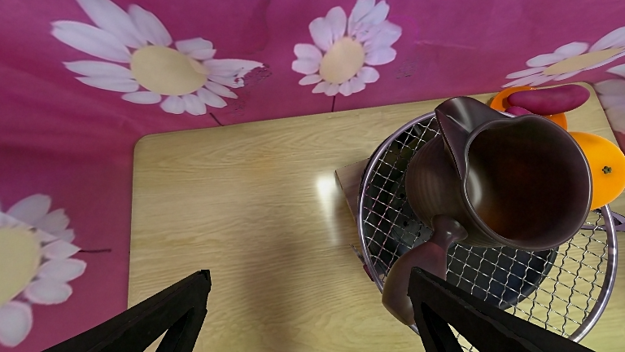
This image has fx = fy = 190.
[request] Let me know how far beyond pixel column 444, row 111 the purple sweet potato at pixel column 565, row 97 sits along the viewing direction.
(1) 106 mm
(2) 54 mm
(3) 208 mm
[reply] 3
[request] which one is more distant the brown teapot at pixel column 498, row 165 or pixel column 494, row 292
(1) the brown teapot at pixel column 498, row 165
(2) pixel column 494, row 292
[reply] 2
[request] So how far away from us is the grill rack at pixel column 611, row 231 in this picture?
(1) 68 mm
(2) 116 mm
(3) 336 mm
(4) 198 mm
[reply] 4
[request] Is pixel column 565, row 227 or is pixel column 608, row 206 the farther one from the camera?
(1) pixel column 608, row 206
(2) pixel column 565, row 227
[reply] 1
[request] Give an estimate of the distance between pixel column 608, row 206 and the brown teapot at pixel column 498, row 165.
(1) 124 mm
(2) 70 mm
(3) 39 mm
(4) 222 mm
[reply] 1
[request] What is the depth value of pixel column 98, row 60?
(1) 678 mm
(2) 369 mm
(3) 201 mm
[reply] 3
